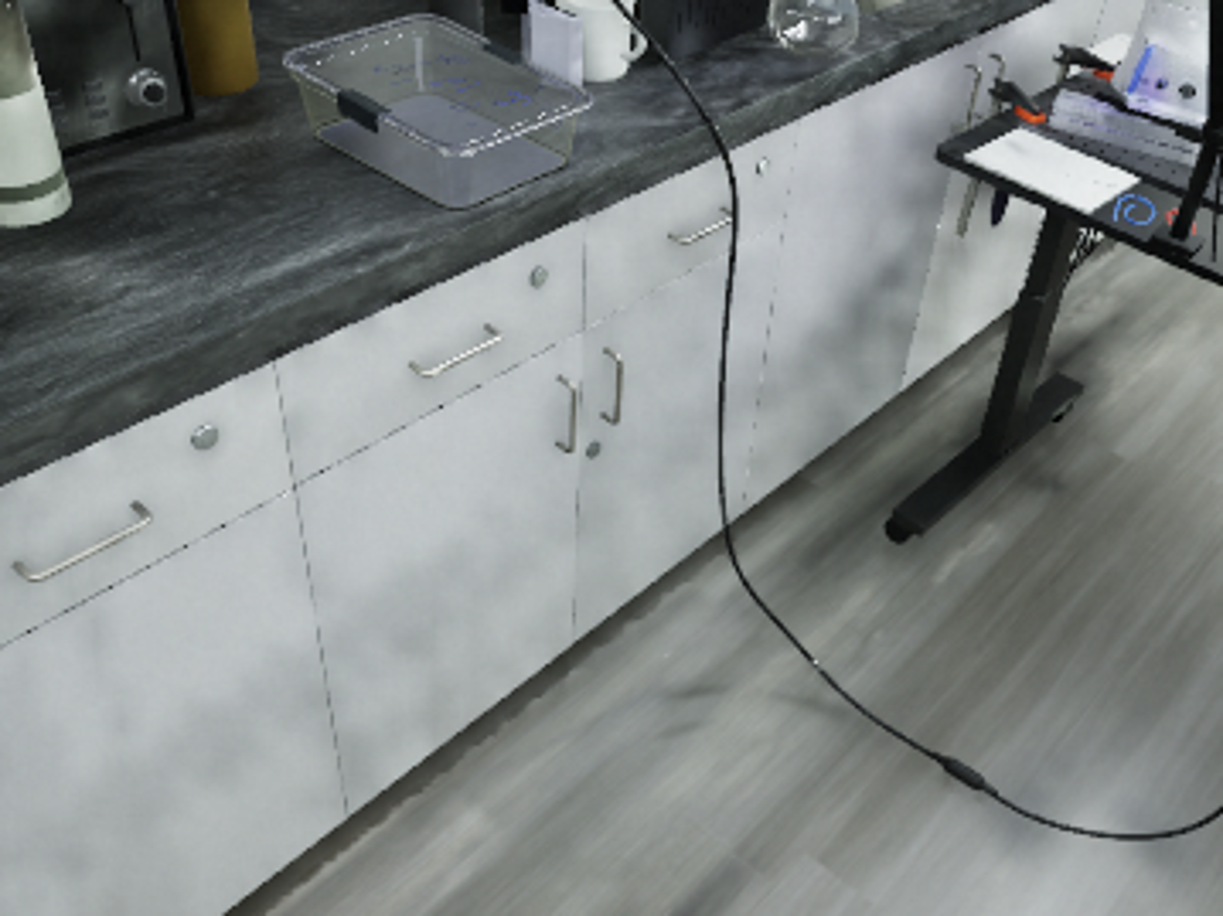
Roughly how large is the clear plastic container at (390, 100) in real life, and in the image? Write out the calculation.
True size ≈ 28.9 cm
Edge pixels: (308, 44), (559, 169)
Apparent size = √((559 − 308)² + (169 − 44)²) = 280 px
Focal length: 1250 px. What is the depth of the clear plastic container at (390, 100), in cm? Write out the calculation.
Distance = focal length × true size ÷ apparent size = 1250 × 28.9 ÷ 280 = 129.0 cm
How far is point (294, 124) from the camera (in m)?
1.352
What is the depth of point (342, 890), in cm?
160.3
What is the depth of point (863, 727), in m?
1.903
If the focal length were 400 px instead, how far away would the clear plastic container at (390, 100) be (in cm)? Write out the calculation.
Distance = focal length × true size ÷ apparent size = 400 × 28.9 ÷ 280 = 41.3 cm
